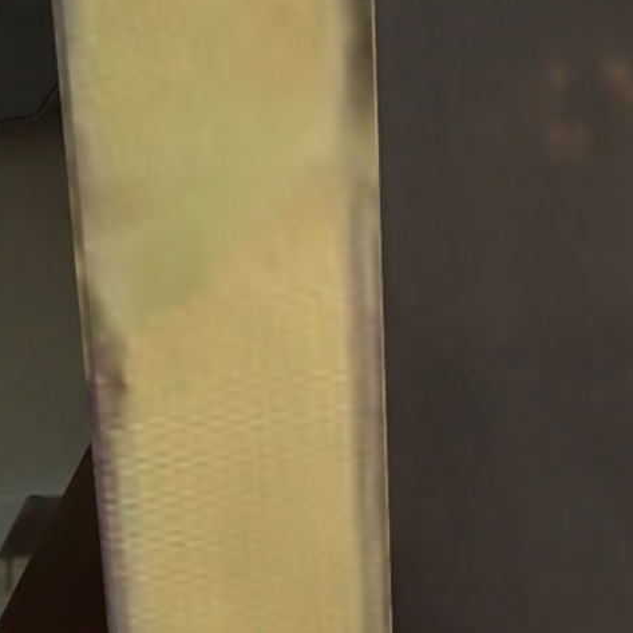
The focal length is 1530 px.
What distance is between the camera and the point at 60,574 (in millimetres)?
713

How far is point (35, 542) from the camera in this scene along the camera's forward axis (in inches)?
31.30

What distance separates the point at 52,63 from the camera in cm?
93.4

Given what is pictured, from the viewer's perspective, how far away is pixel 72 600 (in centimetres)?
68.4

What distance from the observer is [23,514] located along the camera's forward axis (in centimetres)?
83.1
